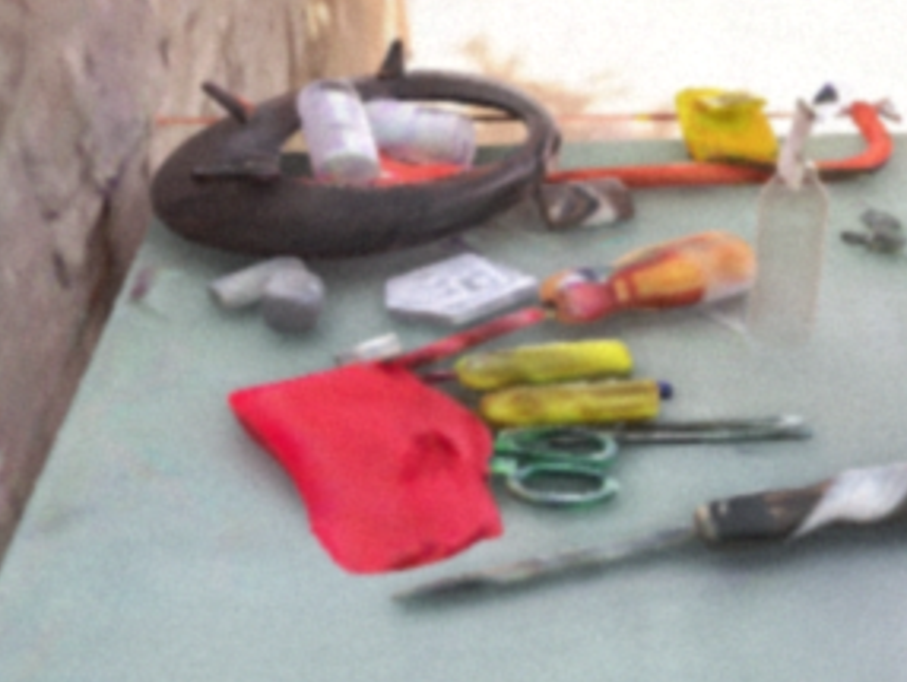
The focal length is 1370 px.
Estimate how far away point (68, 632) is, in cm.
51.9
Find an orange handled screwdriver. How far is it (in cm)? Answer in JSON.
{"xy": [686, 271], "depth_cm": 66.8}
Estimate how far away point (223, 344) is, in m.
0.665
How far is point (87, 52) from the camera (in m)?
0.718
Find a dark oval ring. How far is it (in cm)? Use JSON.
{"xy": [204, 176], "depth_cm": 70.2}
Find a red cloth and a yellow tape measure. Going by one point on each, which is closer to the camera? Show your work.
Red cloth: pixel (423, 502), depth ≈ 56.5 cm
Yellow tape measure: pixel (727, 137), depth ≈ 78.4 cm
Compare the depths: 56.5 < 78.4
Answer: red cloth
